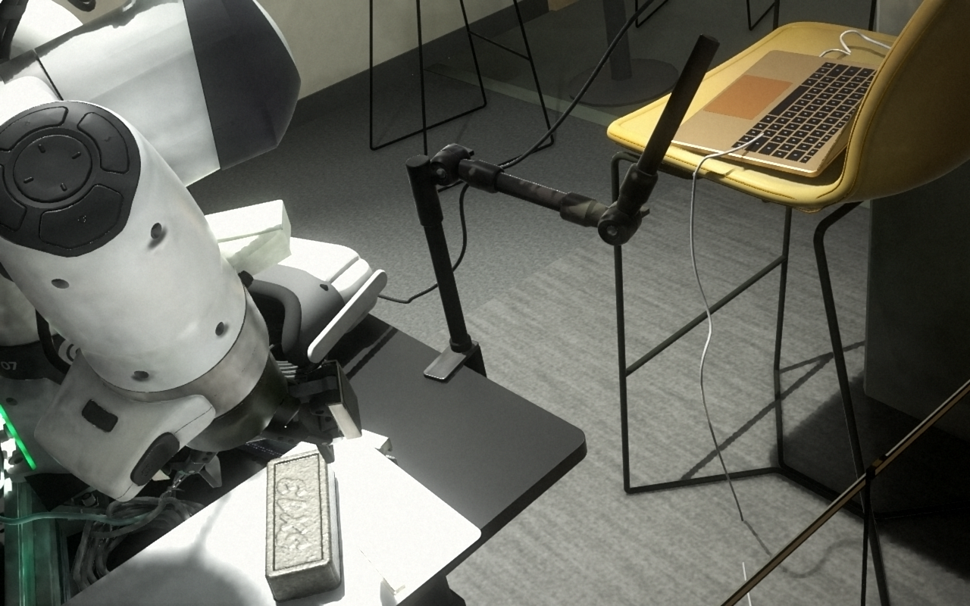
how wide would u say the grey rectangular block is
Answer:
My estimate is 5.7 cm.
Estimate how far from the lens the grey rectangular block is.
Answer:
79.7 cm from the camera.
